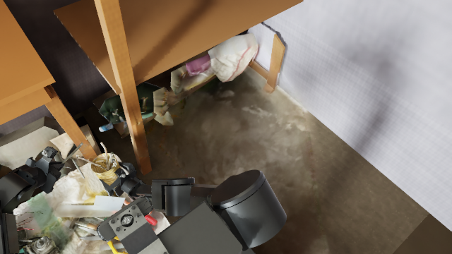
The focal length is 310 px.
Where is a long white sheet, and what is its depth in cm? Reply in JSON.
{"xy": [101, 208], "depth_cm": 122.8}
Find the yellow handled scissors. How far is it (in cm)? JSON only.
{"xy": [94, 238], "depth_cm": 116.2}
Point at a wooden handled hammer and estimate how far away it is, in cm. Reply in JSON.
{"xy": [75, 219], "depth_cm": 119.8}
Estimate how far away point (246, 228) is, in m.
0.574
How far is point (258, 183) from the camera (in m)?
0.581
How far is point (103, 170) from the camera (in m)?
1.290
